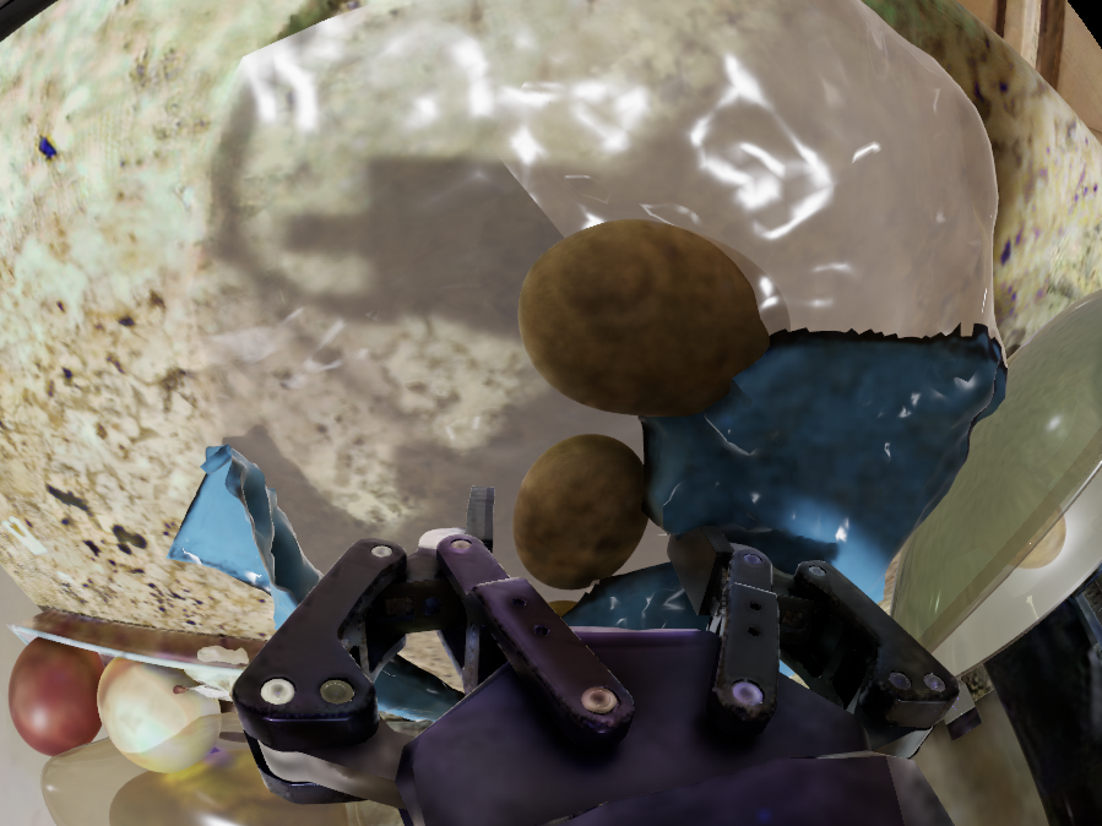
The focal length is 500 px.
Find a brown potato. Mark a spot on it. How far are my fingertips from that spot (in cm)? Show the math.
Where the fingertips would meet: at (583, 514), depth ≈ 16.8 cm
Brown potato: at (595, 533), depth ≈ 14.8 cm
Ahead = object depth - fingertip depth = 14.8 - 16.8 = -2.0 cm
Right of the fingertips ≈ 0.0 cm
Down from the fingertips ≈ 0.3 cm
Distance = √(ahead² + right² + down²) = √((-2.0)² + 0.0² + 0.3²) = 2.0 cm
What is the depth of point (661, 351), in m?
0.107
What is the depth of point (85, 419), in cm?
16.4
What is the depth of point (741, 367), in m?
0.112
